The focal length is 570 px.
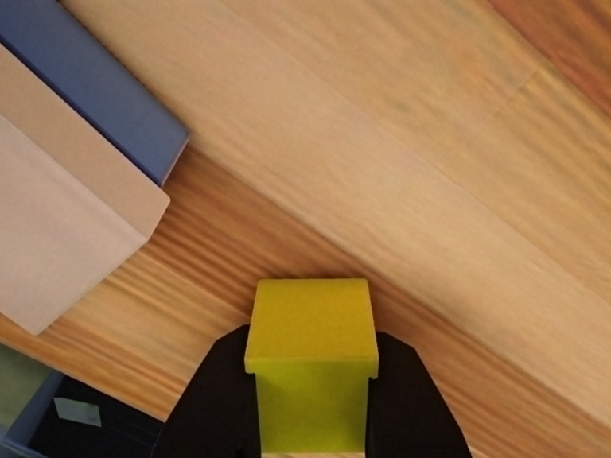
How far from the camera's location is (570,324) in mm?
149

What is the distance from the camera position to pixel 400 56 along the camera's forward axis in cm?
11.6

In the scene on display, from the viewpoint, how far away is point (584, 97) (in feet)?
0.392

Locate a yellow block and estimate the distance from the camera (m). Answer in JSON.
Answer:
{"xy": [329, 338], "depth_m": 0.122}

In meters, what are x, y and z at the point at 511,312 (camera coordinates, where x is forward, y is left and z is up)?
(0.148, -0.054, -0.022)

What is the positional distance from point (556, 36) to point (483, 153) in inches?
1.09

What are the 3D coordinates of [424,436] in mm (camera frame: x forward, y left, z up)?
(105, -22, -38)

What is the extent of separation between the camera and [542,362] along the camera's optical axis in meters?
0.156

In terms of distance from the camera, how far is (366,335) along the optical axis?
0.123m

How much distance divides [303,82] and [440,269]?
0.190ft

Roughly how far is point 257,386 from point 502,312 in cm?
6.8

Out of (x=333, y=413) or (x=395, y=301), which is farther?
(x=395, y=301)

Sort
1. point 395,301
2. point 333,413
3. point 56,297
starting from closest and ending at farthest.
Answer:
point 56,297
point 333,413
point 395,301

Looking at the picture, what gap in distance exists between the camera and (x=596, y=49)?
0.376 feet

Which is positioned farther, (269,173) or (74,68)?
(269,173)

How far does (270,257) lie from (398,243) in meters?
0.032

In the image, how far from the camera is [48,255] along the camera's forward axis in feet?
0.289

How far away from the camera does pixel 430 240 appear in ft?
0.450
